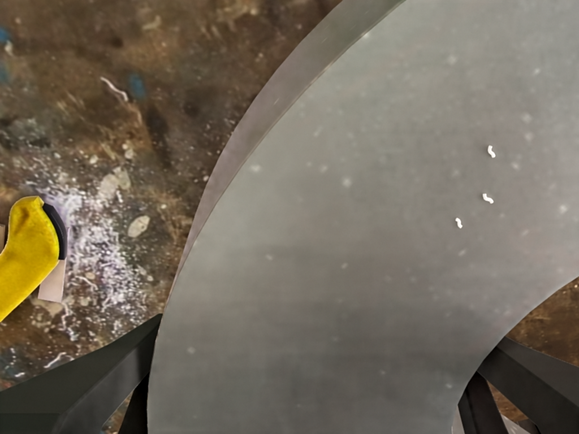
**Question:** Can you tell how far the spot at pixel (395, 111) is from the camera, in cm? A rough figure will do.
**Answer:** 12 cm

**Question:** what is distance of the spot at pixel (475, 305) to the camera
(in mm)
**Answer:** 138 mm

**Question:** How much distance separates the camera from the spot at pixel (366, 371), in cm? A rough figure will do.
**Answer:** 15 cm

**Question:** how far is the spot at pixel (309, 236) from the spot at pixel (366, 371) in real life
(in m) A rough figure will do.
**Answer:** 0.04 m

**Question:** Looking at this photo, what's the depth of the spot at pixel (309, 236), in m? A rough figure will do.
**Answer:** 0.13 m

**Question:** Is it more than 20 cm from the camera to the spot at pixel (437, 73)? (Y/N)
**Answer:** N

